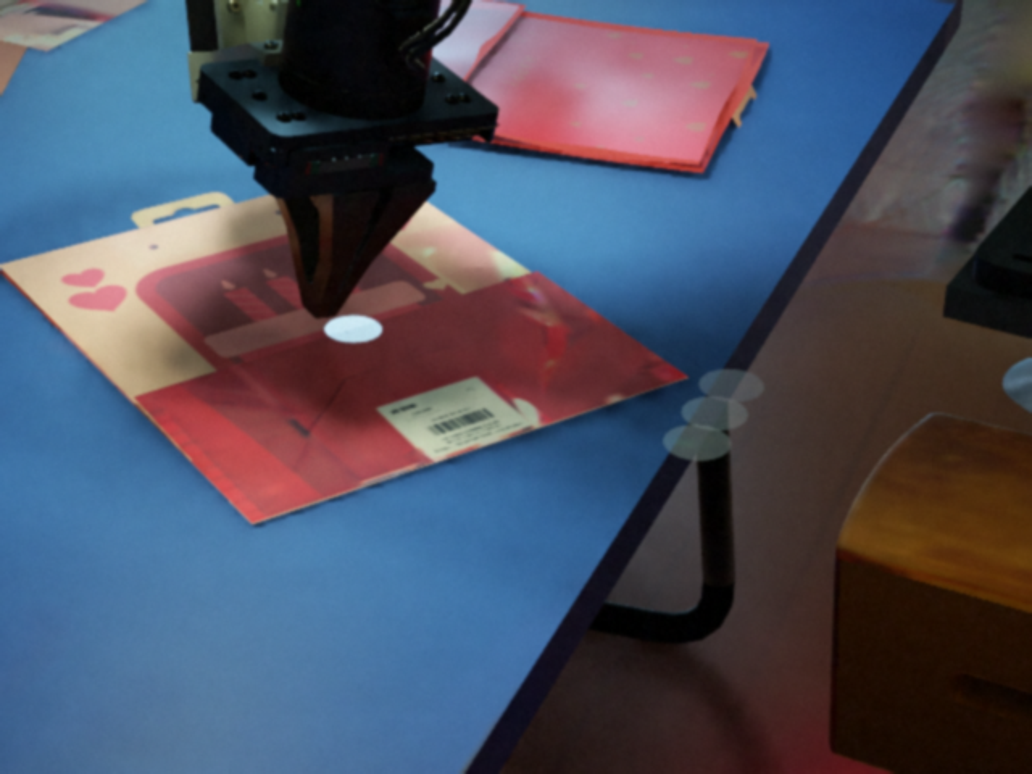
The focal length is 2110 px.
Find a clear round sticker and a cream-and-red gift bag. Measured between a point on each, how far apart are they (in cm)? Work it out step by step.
Clear round sticker: at (339, 331), depth ≈ 86.7 cm
Cream-and-red gift bag: at (441, 365), depth ≈ 84.8 cm
Difference in the image plane ≈ 4.5 cm
Depth difference = 86.7 - 84.8 = 1.9 cm
Straight-line distance = √(difference in the image plane² + depth difference²) = √(4.5² + 1.9²) = 4.9 cm
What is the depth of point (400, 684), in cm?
67.6
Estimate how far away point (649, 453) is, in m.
0.797
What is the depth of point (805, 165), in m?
1.025
